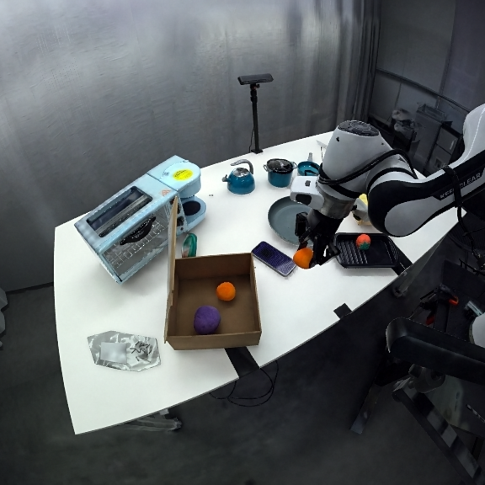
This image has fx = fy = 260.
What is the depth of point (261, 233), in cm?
92.0
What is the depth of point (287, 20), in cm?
124.8
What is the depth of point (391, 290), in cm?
149.8
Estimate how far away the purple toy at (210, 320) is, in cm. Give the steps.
True size ≈ 7.1 cm
Endpoints: (193, 320), (220, 320)
Apparent size = 220 - 193 = 27 px
Distance = focal length · true size / apparent size = 260 · 7.1 / 27 = 68.4 cm
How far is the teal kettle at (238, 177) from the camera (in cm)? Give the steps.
True size ≈ 13.2 cm
Endpoints: (221, 180), (252, 175)
Apparent size = √((252 - 221)² + (180 - 175)²) = 31 px
Distance = focal length · true size / apparent size = 260 · 13.2 / 31 = 110.7 cm
